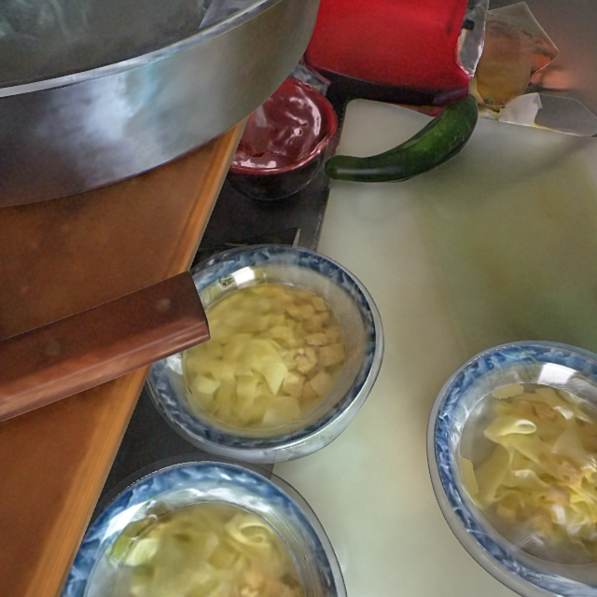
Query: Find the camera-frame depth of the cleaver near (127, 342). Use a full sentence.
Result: The distance between the lens and the cleaver near (127, 342) is 21.2 cm.
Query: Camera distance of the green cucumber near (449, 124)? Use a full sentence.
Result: The z-distance from the camera to the green cucumber near (449, 124) is 70.5 cm.
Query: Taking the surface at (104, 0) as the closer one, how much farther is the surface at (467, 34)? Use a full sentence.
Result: Along the optical axis, the surface at (467, 34) is offset behind the surface at (104, 0) by 43.7 cm.
